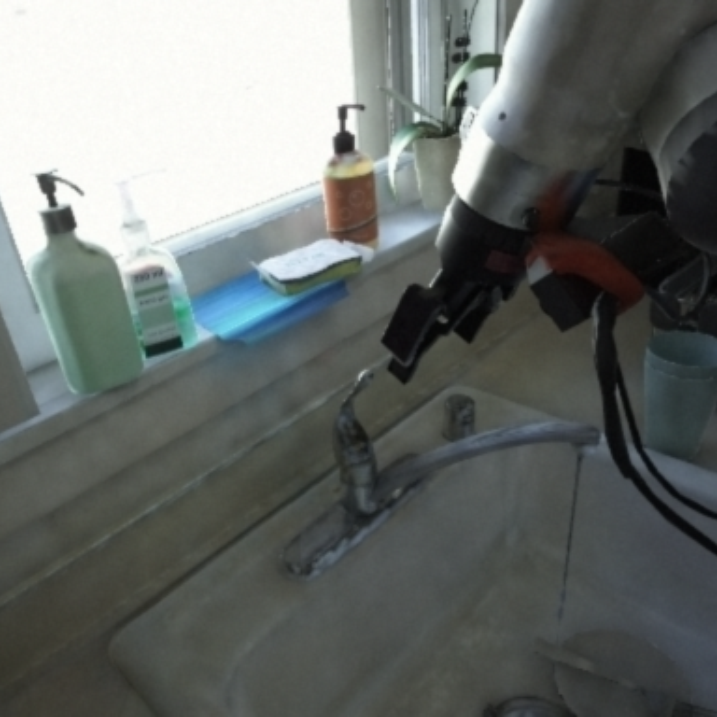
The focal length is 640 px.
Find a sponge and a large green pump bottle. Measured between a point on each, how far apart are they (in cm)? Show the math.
Sponge: at (282, 271), depth ≈ 74.0 cm
Large green pump bottle: at (84, 297), depth ≈ 54.7 cm
Offset across the image ≈ 17.8 cm
Depth offset = 74.0 - 54.7 = 19.3 cm
Total distance = √(offset across the image² + depth offset²) = √(17.8² + 19.3²) = 26.3 cm
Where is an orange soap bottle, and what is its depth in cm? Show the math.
Pixel: (353, 202)
Opposite edges: (325, 202), (375, 199)
Apparent span = √((375 - 325)² + (202 - 199)²) = 50 px
Physical span ≈ 6.2 cm
Distance from the camera = focal length × physical span / apparent span = 640 × 6.2 / 50 = 79.4 cm
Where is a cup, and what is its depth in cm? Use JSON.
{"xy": [695, 404], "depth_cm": 73.6}
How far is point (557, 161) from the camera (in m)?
0.38
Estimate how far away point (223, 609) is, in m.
0.68
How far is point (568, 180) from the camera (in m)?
0.39
